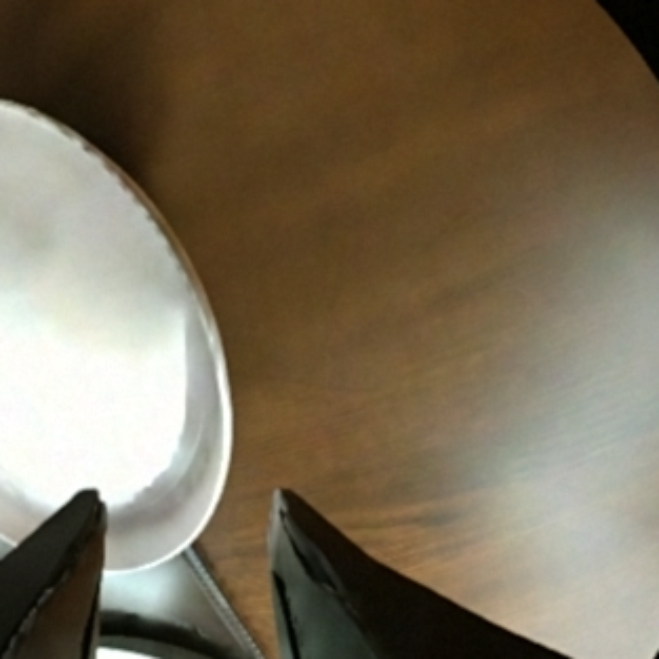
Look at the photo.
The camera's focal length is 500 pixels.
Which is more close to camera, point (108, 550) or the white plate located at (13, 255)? The white plate located at (13, 255).
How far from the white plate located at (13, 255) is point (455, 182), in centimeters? Approximately 14.8 centimeters.
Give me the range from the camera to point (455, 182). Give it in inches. Approximately 6.1 inches.
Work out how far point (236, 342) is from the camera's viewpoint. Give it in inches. Approximately 6.8 inches.
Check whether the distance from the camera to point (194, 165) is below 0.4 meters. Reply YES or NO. YES.
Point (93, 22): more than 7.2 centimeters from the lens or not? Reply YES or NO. YES.
